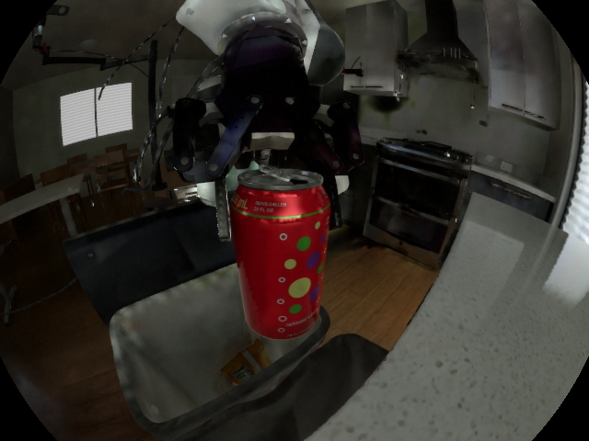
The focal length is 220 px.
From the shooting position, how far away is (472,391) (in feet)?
0.21

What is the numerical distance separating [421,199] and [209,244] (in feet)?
4.99

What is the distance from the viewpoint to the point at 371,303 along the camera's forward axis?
129.4cm

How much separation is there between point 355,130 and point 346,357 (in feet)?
1.09

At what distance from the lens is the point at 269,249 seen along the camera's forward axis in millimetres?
121

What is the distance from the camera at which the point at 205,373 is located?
0.47 metres

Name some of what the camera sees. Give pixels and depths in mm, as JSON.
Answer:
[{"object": "oven door", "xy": [424, 243], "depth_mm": 1523}, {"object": "red soda can", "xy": [276, 278], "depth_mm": 129}]

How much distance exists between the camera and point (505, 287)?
13.2cm

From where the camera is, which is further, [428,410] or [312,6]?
[312,6]

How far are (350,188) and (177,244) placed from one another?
184.7 centimetres

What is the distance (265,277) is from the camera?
13.0cm

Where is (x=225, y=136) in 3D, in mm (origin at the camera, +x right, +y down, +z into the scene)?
(-43, -53, 130)

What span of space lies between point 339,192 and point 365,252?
180.7 centimetres

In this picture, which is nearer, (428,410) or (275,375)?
(428,410)

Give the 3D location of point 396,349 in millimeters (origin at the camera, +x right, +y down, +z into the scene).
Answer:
(56, 71, 99)

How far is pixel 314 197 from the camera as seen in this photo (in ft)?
0.40

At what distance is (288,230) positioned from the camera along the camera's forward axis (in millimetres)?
117

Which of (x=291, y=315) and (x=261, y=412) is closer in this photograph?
(x=291, y=315)
